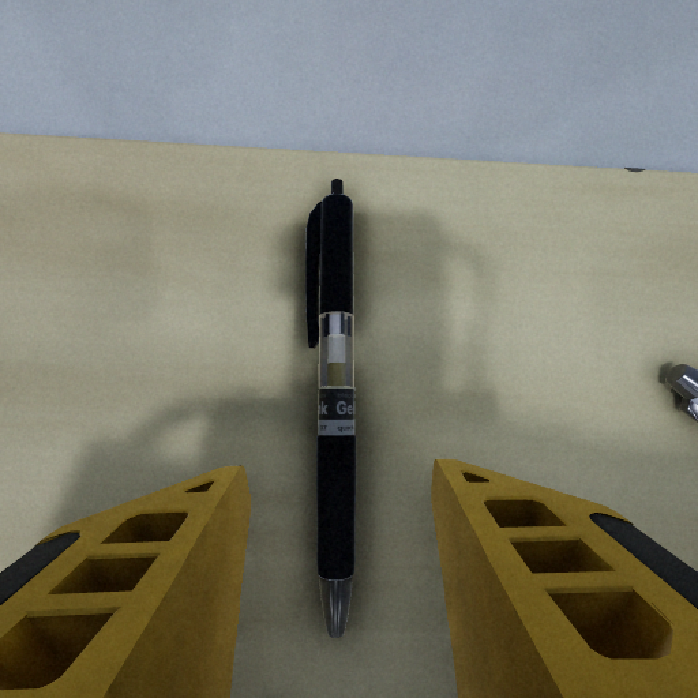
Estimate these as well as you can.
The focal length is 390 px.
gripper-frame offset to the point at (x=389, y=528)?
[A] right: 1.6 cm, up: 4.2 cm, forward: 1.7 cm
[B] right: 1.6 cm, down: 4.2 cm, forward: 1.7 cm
[B] right: 1.6 cm, down: 4.2 cm, forward: 1.7 cm
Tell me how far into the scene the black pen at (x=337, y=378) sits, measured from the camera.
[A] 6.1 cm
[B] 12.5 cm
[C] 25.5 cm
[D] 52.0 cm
[B] 12.5 cm
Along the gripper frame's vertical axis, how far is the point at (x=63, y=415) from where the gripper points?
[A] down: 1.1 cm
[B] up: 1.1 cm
[A] down: 1.1 cm
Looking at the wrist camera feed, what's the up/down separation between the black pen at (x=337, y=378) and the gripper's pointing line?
up: 0.4 cm
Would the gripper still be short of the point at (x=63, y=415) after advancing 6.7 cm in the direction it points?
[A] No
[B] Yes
[A] No
